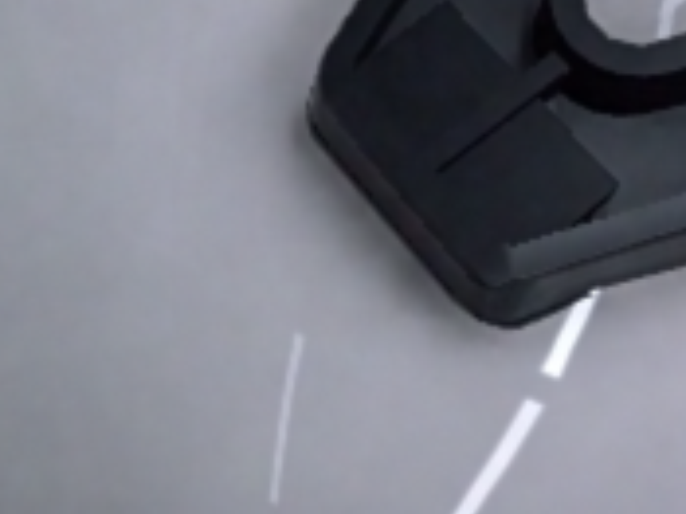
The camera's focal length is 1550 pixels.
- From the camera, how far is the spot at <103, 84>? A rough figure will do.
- 7 cm
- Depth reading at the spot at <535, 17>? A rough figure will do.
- 7 cm
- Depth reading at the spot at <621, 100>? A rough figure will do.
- 7 cm
